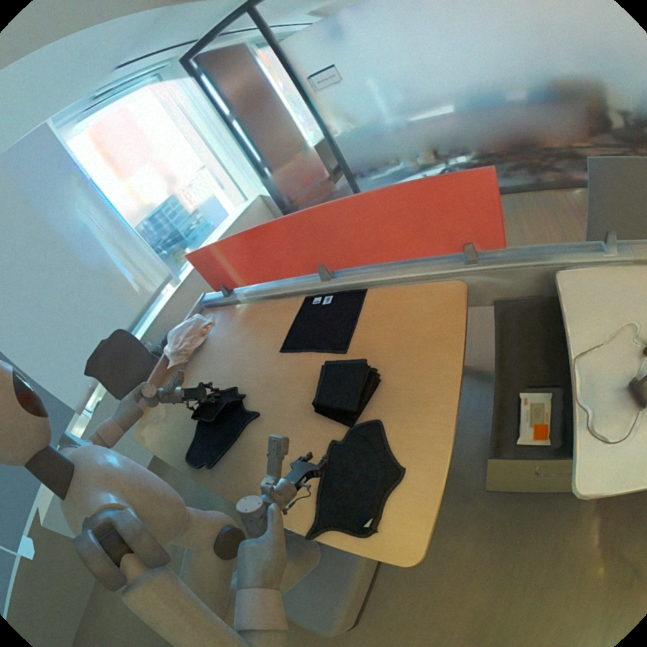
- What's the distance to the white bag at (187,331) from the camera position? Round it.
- 151 cm
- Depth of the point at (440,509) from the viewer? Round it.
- 112 cm
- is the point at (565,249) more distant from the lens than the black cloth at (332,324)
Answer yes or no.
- no
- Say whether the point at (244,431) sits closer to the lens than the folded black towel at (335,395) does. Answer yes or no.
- no
